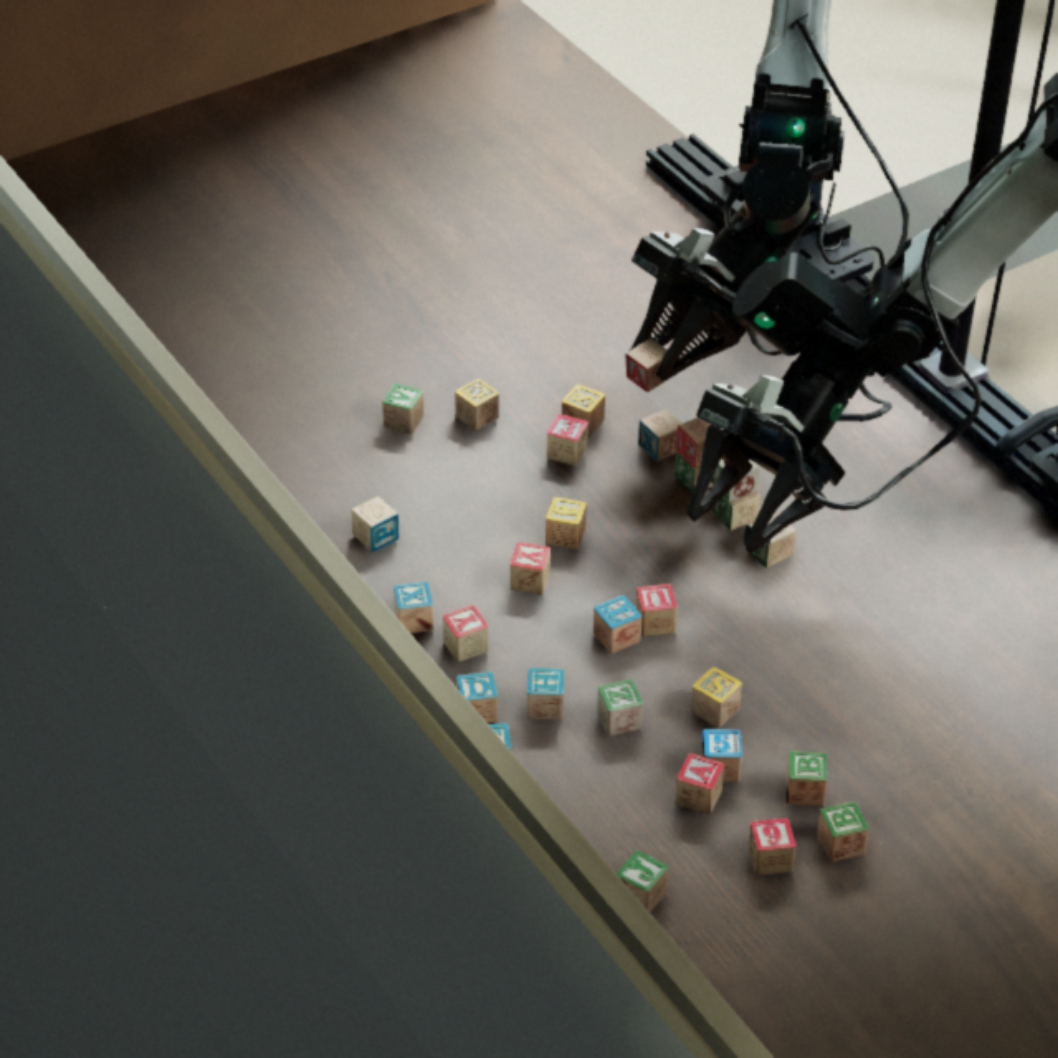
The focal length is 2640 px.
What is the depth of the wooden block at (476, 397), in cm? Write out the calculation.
Actual size ≈ 4.8 cm
Edges: (476, 378), (476, 429)
Size in pixels = 429 - 378 = 51 px
Depth = focal length * actual size / size in pixels = 2640 * 4.8 / 51 = 248.5 cm
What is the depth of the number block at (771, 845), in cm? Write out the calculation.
Actual size ≈ 4.0 cm
Edges: (769, 820), (774, 872)
Size in pixels = sqrt((774 - 769)^2 + (872 - 820)^2) = 52 px
Depth = focal length * actual size / size in pixels = 2640 * 4.0 / 52 = 203.1 cm
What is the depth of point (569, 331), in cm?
253.0
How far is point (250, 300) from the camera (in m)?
2.562
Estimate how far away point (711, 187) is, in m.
2.635
